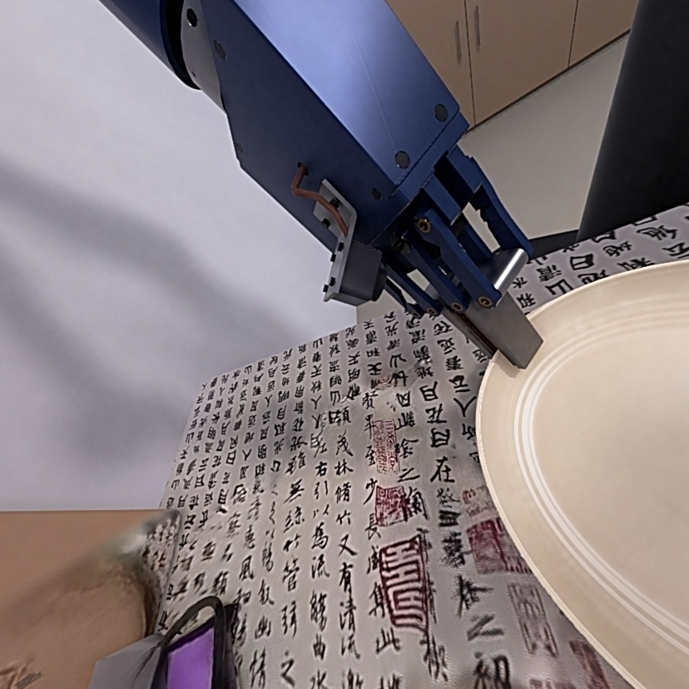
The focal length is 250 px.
How far into the scene is the surface at (412, 296), counting from the camera, in meters? Round it.
Answer: roughly 0.15 m
How far into the scene is the surface at (40, 643), counting from the camera, in meters? Round it.
Answer: roughly 0.22 m
How far into the scene is the surface at (408, 101), counting from the camera, in meters? Round it.
Answer: roughly 0.09 m
How far into the scene is the surface at (473, 321), counting from the camera, in meters? Round it.
Answer: roughly 0.14 m
How far into the scene is the surface at (454, 228), counting from the camera, in meters? Round it.
Answer: roughly 0.11 m
How far into the scene is the surface at (226, 39), counting from the camera, in meters? Round it.
Answer: roughly 0.09 m
What's the distance from my viewpoint to the surface at (225, 36), in meters? Round it.
Answer: roughly 0.09 m
Distance of the surface at (473, 321) relative to the surface at (40, 643), in meters? Round it.
Answer: roughly 0.46 m
